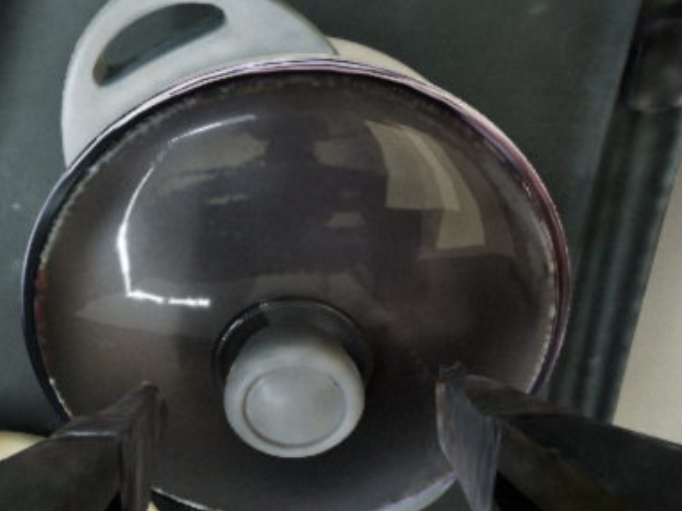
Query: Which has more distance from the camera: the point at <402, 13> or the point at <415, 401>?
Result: The point at <402, 13>
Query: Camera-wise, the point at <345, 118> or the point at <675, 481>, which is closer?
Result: The point at <675, 481>
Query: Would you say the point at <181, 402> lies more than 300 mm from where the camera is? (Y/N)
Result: N
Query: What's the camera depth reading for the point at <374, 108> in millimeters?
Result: About 144 mm
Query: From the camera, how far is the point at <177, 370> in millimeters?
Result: About 158 mm
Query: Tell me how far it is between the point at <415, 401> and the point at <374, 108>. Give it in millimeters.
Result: About 63 mm
